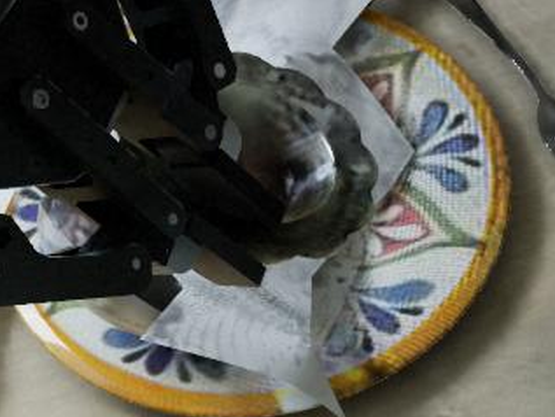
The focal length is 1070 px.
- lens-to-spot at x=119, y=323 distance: 461 mm.
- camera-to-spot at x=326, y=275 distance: 528 mm.
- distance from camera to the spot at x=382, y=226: 540 mm.
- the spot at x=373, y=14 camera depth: 613 mm.
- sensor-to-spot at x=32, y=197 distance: 561 mm.
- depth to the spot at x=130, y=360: 500 mm.
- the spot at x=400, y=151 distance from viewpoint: 557 mm.
